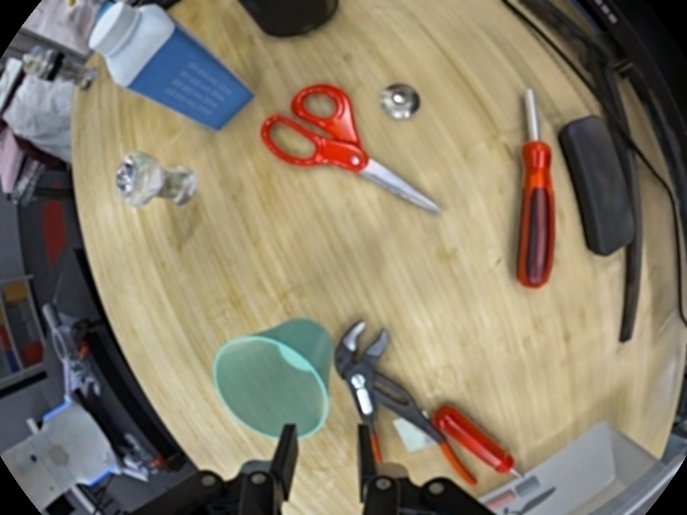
the scissors at (344,130) range from camera: 19.7 centimeters
the teal cup at (280,358) camera range: 22.8 centimeters
depth reading for the red handled screwdriver at (535,212): 16.0 centimeters
viewer distance to the black whiteboard eraser at (593,200): 15.1 centimeters
measured depth of pixel (102,305): 35.2 centimeters
3D distance between the teal cup at (280,358) and the black whiteboard eraser at (593,200): 30.0 centimeters
3D distance between the red handled screwdriver at (535,212) and the scissors at (344,130): 15.6 centimeters
